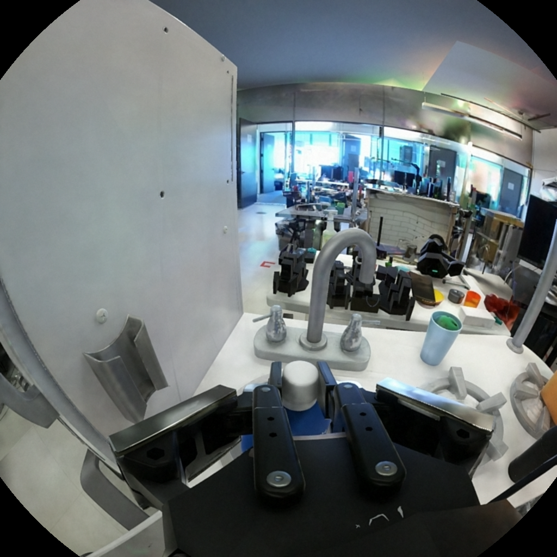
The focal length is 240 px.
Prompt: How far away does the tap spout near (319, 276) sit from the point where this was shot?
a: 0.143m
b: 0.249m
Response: b

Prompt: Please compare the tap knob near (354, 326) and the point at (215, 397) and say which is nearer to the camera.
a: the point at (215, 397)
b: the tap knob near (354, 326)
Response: a

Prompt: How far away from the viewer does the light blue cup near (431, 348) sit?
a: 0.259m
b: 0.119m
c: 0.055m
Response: a

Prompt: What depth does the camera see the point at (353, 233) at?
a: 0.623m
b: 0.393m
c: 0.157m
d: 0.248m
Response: d

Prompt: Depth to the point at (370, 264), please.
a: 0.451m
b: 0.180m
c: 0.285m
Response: c

